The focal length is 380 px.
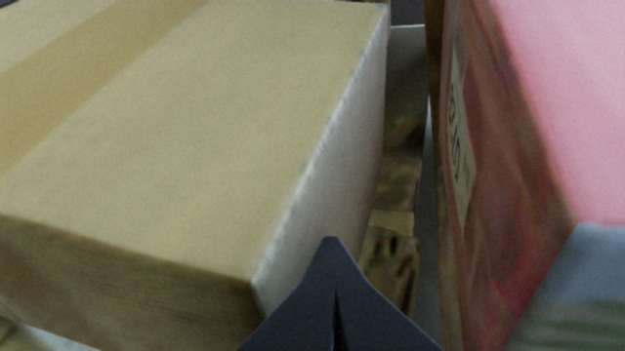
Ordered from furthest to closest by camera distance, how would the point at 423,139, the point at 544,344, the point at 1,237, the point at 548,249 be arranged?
the point at 423,139
the point at 1,237
the point at 544,344
the point at 548,249

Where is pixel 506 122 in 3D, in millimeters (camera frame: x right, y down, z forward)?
(36, -10, 71)

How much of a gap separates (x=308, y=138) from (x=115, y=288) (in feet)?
0.203

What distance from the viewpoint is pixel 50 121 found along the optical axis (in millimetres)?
115

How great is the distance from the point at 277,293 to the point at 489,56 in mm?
69

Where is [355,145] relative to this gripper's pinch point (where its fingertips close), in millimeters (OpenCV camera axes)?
(10, -34, 23)

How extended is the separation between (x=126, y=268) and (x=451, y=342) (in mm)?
120

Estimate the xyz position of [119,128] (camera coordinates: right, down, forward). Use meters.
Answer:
(-0.055, -0.014, 0.110)

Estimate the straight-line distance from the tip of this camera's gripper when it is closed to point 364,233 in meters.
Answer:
0.080

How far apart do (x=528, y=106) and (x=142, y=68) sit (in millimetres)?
123

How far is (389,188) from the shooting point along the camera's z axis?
246 mm

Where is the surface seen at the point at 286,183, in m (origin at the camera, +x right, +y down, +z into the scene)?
(-0.006, 0.002, 0.088)

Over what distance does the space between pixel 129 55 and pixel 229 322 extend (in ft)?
0.357

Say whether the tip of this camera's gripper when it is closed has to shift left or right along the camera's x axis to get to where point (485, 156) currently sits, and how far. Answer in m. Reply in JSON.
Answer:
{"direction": "right", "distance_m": 0.034}

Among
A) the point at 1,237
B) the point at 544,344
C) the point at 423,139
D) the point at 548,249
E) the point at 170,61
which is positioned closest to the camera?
the point at 548,249

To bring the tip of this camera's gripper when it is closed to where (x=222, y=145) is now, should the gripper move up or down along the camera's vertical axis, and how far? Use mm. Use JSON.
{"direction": "up", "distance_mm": 31}

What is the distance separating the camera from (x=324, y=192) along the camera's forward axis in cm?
10.9

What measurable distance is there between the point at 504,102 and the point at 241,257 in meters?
0.058

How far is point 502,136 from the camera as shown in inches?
2.90

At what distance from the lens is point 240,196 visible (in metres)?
0.087

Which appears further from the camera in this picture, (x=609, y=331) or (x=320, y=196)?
(x=320, y=196)

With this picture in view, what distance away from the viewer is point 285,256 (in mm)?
85

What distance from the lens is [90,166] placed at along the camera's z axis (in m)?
0.099

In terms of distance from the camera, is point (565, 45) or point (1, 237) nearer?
point (565, 45)

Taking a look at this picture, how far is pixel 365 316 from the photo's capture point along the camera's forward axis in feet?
0.219

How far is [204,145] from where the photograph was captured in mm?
101

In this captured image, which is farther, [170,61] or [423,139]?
[423,139]
